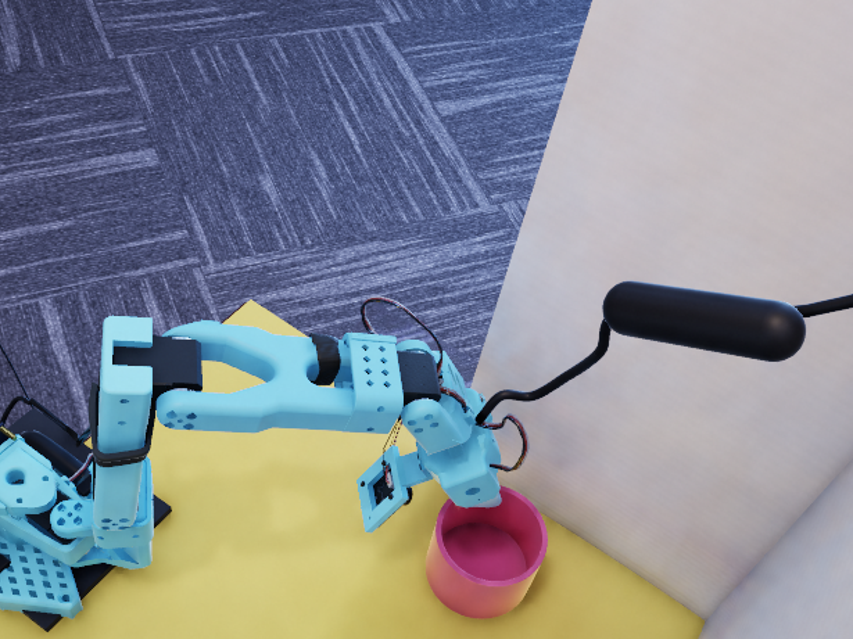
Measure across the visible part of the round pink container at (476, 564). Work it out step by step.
Actual span ≈ 9.7 cm
Endpoints: (453, 611), (513, 490)
Apparent span = √((513 − 453)² + (611 − 490)²) = 135 px
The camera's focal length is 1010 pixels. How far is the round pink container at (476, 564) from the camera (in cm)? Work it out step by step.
Depth = focal length × actual span / apparent span = 1010 × 9.7 / 135 = 72.6 cm
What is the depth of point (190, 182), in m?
1.939
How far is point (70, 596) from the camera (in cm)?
67.5
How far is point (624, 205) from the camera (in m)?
0.548
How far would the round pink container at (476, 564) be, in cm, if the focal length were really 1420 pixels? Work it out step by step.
Depth = focal length × actual span / apparent span = 1420 × 9.7 / 135 = 102.0 cm
